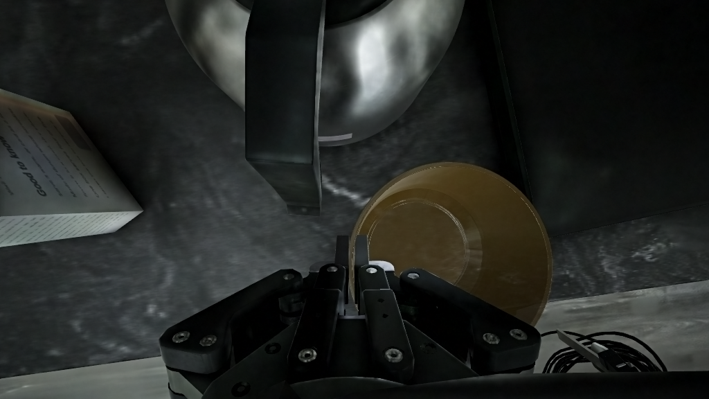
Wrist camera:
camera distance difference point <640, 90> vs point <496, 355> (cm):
16.3
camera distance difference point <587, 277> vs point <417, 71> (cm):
10.0
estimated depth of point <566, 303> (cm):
116.0
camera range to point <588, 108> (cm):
27.1
